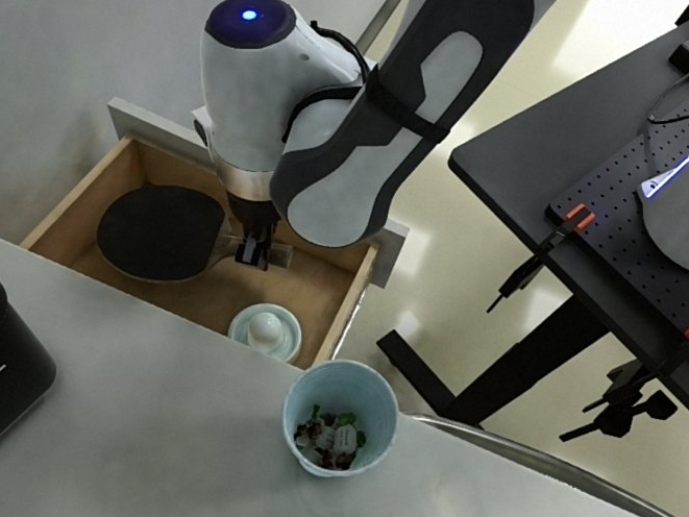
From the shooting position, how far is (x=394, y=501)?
478mm

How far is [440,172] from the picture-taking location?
1921 mm

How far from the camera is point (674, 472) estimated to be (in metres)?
1.403

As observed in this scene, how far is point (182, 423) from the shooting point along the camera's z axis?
496mm

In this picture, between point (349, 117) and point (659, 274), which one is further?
point (659, 274)

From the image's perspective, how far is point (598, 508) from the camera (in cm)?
49.7

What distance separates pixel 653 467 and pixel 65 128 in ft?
5.527

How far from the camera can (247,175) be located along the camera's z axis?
51.4cm

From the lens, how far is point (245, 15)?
1.387 ft

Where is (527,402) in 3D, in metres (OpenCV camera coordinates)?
(0.566, 0.445, 1.467)

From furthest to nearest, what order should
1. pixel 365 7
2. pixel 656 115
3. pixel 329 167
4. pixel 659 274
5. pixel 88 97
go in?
1. pixel 365 7
2. pixel 656 115
3. pixel 88 97
4. pixel 659 274
5. pixel 329 167

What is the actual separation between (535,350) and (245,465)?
1.997ft

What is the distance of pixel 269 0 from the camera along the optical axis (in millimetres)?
432

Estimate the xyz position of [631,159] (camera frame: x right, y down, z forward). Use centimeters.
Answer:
(43.8, -15.0, 74.5)

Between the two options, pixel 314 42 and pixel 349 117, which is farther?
pixel 314 42

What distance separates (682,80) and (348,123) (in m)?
0.829

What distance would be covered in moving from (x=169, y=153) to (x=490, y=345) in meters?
1.147
